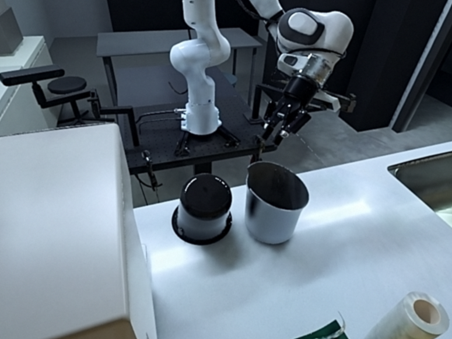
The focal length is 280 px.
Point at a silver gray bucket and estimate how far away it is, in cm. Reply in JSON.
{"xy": [275, 198], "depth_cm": 83.3}
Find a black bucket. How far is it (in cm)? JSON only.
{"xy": [197, 222], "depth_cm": 66.3}
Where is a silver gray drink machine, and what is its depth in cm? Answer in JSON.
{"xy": [69, 289], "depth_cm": 25.1}
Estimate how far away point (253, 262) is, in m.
0.69
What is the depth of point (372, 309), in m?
0.62
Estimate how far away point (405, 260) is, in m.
0.72
